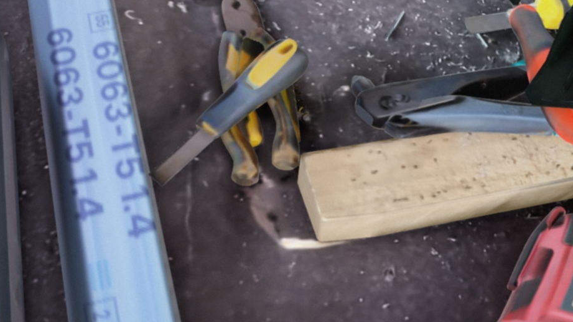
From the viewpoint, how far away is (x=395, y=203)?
21.13 inches

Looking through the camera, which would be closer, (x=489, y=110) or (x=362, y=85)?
(x=489, y=110)

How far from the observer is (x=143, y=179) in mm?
518

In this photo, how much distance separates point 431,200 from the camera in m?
0.540

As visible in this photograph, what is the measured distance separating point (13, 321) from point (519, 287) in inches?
13.30

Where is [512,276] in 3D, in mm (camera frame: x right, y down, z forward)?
(157, 81, 518)

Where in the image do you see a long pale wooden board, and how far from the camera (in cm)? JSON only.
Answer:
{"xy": [408, 174], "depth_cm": 54.9}

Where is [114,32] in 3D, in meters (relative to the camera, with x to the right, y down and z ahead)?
(-0.134, -0.100, 0.583)

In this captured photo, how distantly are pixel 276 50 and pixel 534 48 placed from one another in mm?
206

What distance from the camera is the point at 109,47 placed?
1.888 ft

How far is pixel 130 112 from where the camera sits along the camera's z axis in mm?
546

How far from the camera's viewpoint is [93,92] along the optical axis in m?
0.554

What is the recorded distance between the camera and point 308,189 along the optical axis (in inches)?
21.56

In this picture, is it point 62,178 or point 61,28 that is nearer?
point 62,178

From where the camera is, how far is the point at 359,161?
21.74 inches

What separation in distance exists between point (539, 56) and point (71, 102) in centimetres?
32.8

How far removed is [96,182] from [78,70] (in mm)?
99

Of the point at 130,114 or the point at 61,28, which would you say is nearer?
the point at 130,114
